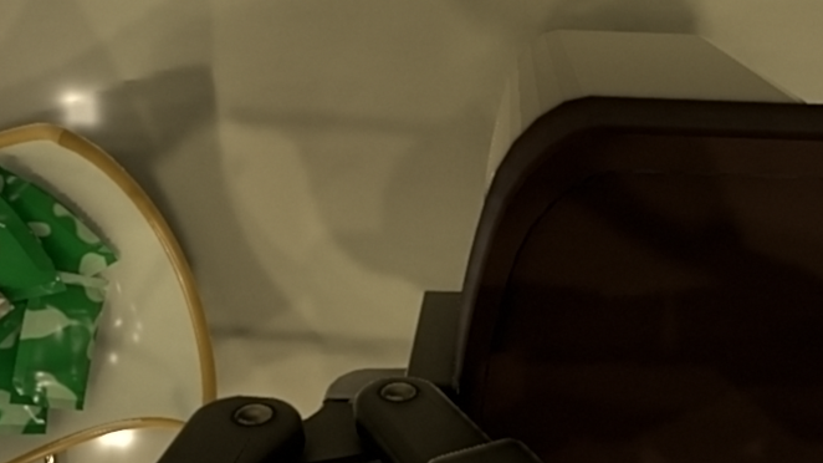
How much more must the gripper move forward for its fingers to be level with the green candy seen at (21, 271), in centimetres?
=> 5.6 cm
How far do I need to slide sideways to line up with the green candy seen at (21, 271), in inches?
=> left: 6.0 in
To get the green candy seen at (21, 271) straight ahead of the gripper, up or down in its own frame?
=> down
